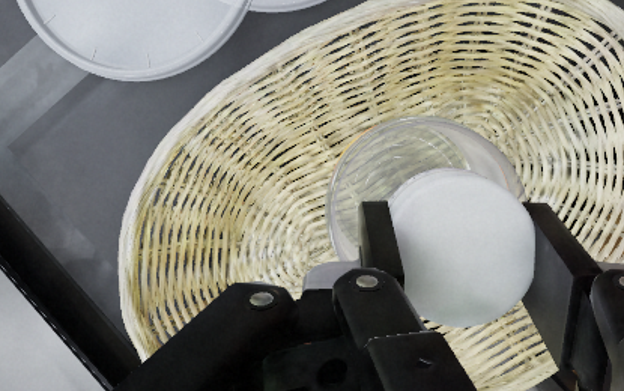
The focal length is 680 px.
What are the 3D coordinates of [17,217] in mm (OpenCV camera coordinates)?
(-140, 10, 327)

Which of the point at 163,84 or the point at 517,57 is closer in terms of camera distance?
the point at 517,57

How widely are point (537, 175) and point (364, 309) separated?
0.727 ft

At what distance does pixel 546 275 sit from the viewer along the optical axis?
0.467 ft

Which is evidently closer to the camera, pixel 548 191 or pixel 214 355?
pixel 214 355

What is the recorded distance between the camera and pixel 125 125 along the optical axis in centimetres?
32.3

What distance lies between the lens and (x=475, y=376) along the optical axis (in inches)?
10.73

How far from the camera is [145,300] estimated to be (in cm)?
27.5

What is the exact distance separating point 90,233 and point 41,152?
1.78 inches

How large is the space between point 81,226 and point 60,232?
0.011 metres

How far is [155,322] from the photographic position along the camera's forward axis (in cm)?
27.5

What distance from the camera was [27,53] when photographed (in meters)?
0.322

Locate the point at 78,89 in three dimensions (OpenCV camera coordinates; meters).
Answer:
(-0.110, -0.050, 0.323)

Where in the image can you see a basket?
(504, 103)

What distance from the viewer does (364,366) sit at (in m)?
0.100

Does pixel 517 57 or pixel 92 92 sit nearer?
pixel 517 57

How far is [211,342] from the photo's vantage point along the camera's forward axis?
103mm

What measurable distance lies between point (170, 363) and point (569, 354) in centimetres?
7.9
